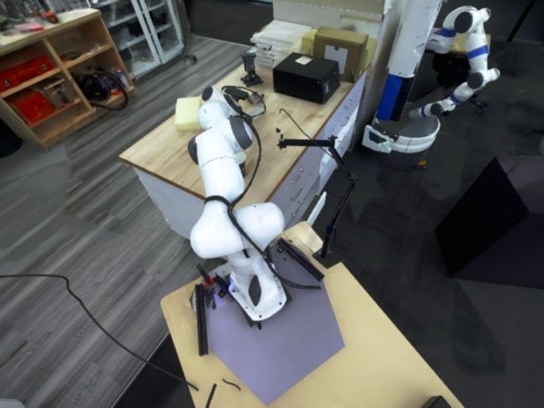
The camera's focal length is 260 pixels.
which one is more distant the drawer seen at x=332, y=124 or the point at x=90, y=232 -> The point at x=90, y=232.
Less than 1.5 m from the camera: is that where the point at x=434, y=158 is? Return a boolean. -> false
distance camera the point at x=320, y=70
Report lengths in m. No need to be exact. -> The depth is 1.5 m.
What depth would a depth sensor at the camera report for the point at x=396, y=195 (m)? No need to be exact. -> Its depth is about 2.2 m.
